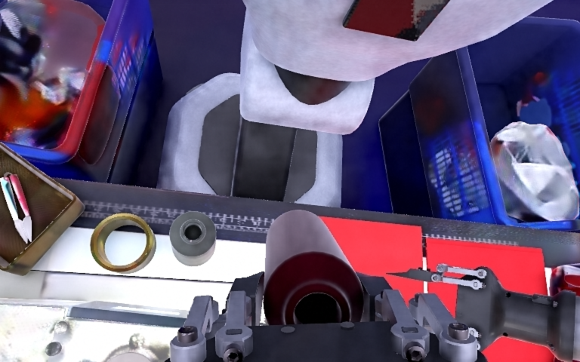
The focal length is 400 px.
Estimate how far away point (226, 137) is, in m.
1.063
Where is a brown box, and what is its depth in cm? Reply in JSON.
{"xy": [43, 204], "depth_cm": 56.0}
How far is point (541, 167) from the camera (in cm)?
109.1
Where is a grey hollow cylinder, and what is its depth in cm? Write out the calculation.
Position in the image: (199, 246)
Edges: (170, 239), (215, 239)
Size in pixels = 215 - 170 = 45 px
Actual size ≈ 5.2 cm
Depth = focal length * actual size / size in pixels = 400 * 5.2 / 45 = 46.2 cm
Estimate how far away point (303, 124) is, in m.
0.561
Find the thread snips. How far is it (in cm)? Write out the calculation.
Position in the image: (26, 227)
Edges: (6, 172), (29, 241)
Size in pixels = sqrt((29 - 6)^2 + (241 - 172)^2) = 73 px
Actual size ≈ 10.4 cm
Depth = focal length * actual size / size in pixels = 400 * 10.4 / 73 = 57.0 cm
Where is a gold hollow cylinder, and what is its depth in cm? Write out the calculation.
Position in the image: (143, 261)
Edges: (123, 213), (123, 273)
Size in pixels = 273 - 213 = 60 px
Actual size ≈ 7.9 cm
Depth = focal length * actual size / size in pixels = 400 * 7.9 / 60 = 52.7 cm
